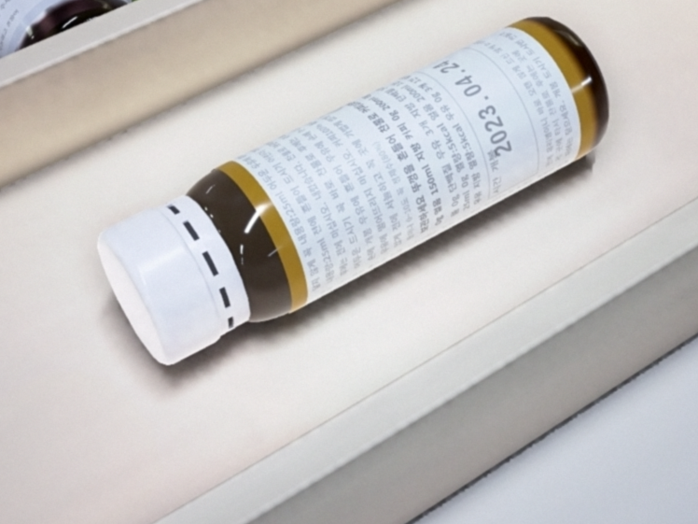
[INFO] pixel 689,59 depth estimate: 9.6 in
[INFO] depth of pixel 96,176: 9.3 in
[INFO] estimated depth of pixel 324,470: 6.5 in
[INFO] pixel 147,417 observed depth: 8.0 in
